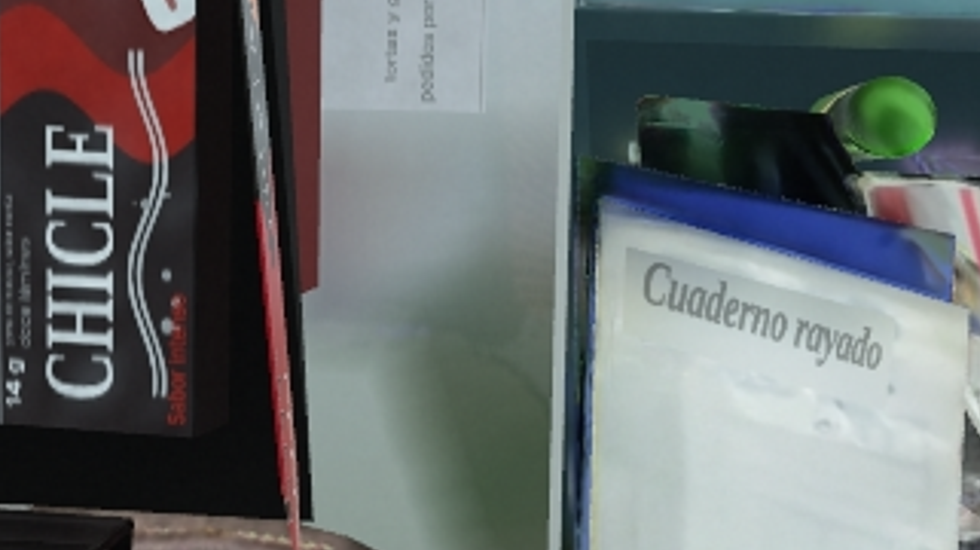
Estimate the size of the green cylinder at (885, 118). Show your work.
Physical size ≈ 2.7 cm
Endpoints: (836, 135), (931, 103)
Size in pixels = √((931 - 836)² + (135 - 103)²) = 100 px
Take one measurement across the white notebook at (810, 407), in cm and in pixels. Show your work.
Physical size ≈ 10.3 cm
Endpoints: (574, 407), (964, 407)
Size in pixels = 964 - 574 = 390 px
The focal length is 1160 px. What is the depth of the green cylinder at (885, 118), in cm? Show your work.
Distance = focal length × physical size / size in pixels = 1160 × 2.7 / 100 = 31.3 cm
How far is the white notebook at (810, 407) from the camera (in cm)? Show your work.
Distance = focal length × physical size / size in pixels = 1160 × 10.3 / 390 = 30.6 cm
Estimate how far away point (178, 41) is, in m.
0.175
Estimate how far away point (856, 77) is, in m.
0.390
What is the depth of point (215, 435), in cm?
19.5
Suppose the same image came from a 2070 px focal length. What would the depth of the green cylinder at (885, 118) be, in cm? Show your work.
Distance = focal length × physical size / size in pixels = 2070 × 2.7 / 100 = 55.9 cm
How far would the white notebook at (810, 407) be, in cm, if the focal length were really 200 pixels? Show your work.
Distance = focal length × physical size / size in pixels = 200 × 10.3 / 390 = 5.3 cm
